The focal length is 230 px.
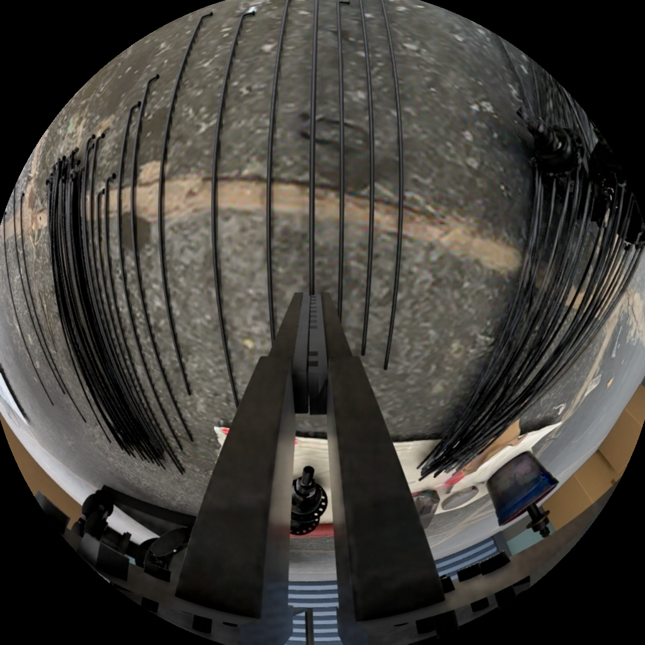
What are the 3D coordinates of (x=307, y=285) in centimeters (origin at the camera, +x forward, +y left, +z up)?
(10.9, 0.7, 1.8)

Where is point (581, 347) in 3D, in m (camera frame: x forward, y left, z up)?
(0.077, -0.159, -0.015)

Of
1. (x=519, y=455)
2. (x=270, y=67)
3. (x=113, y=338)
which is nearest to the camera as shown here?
(x=270, y=67)

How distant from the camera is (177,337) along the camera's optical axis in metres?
0.117

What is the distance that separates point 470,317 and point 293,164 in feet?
0.415

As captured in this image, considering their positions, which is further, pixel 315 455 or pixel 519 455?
pixel 519 455

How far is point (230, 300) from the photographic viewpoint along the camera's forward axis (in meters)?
0.110

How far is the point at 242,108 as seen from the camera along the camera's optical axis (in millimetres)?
72

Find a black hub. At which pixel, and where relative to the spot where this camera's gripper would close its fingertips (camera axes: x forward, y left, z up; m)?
(304, 497), offset (0.039, 0.009, -0.133)

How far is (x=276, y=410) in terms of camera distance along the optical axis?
0.029 meters

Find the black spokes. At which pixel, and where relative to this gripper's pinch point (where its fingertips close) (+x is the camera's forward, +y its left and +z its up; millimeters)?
[532, 318], offset (-6, -120, -4)

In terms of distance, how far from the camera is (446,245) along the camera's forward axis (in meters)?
0.103

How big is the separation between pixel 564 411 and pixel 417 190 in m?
0.387

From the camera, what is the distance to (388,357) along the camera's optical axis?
0.124 m

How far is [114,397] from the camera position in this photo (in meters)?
0.126

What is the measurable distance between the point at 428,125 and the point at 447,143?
0.014m

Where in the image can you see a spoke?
(311,159)

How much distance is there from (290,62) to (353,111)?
0.149 ft

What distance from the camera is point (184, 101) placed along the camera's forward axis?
0.214 ft

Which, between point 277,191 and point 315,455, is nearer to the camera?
point 277,191
